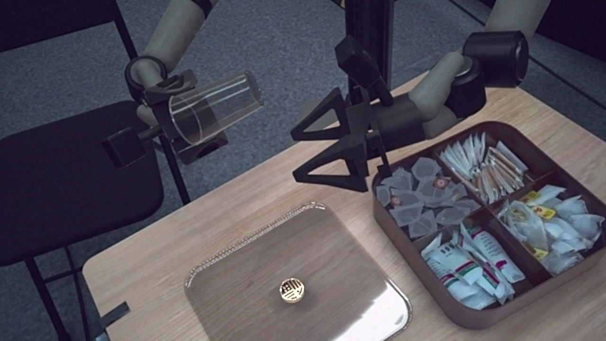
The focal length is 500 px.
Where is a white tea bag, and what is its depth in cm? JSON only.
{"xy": [554, 227], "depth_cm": 67.2}
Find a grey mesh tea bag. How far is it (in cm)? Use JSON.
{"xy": [413, 212], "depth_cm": 70.6}
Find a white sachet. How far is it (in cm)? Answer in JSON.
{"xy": [490, 283], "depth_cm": 63.9}
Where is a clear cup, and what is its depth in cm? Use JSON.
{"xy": [238, 95], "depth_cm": 56.4}
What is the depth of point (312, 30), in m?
2.155
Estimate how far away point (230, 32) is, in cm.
220.5
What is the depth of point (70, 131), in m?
1.231
